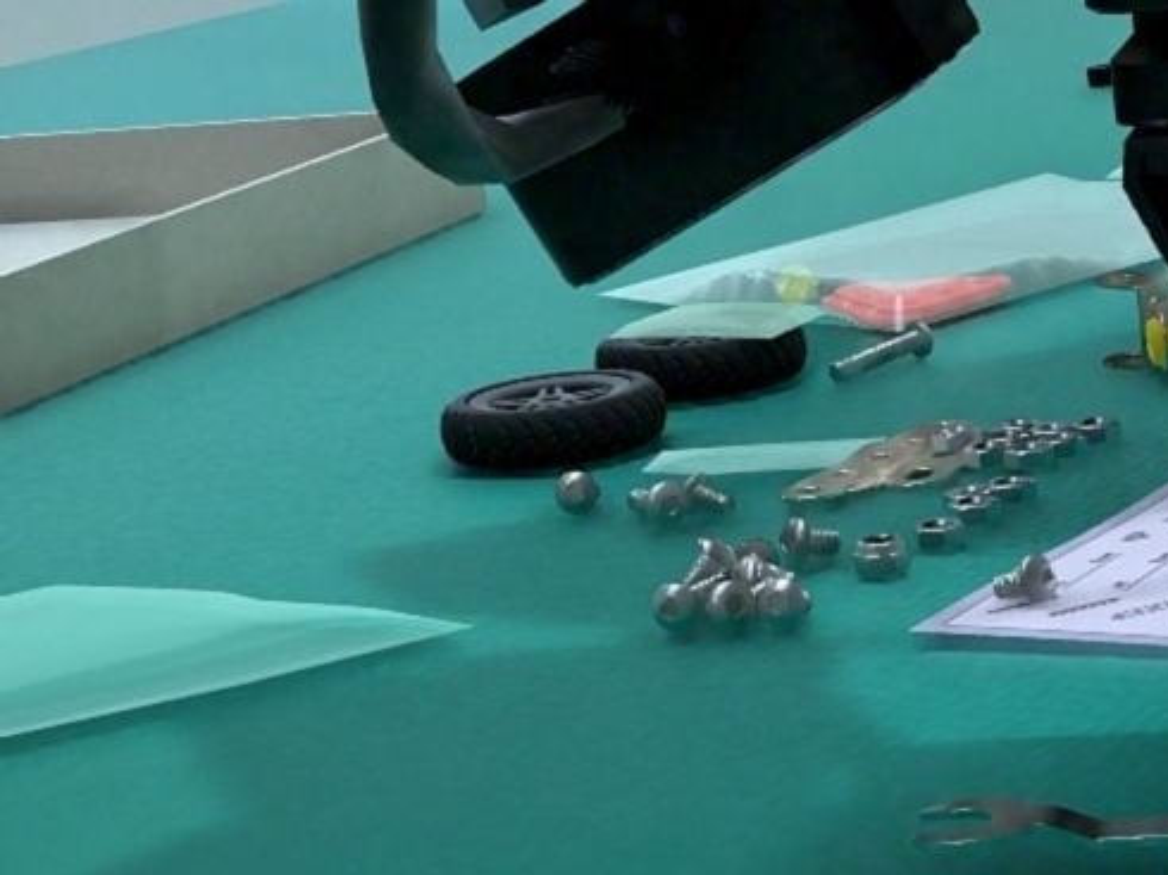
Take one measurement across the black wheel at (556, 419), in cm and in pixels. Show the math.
Real size ≈ 3.6 cm
Endpoints: (441, 436), (664, 404)
Size in the image = √((664 - 441)² + (436 - 404)²) = 225 px
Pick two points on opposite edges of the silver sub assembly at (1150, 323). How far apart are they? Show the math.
Real size ≈ 1.6 cm
Endpoints: (1150, 271), (1150, 366)
Size in the image = 366 - 271 = 95 px
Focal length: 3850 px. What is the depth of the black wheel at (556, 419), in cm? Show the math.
Depth = focal length × real size / size in the image = 3850 × 3.6 / 225 = 61.6 cm
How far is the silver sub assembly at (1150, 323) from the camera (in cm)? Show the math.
Depth = focal length × real size / size in the image = 3850 × 1.6 / 95 = 64.8 cm
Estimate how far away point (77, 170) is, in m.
0.922
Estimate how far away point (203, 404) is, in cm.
69.4
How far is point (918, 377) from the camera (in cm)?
64.7
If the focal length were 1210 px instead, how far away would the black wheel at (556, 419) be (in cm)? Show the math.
Depth = focal length × real size / size in the image = 1210 × 3.6 / 225 = 19.4 cm
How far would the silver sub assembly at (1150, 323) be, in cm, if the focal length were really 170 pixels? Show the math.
Depth = focal length × real size / size in the image = 170 × 1.6 / 95 = 2.9 cm
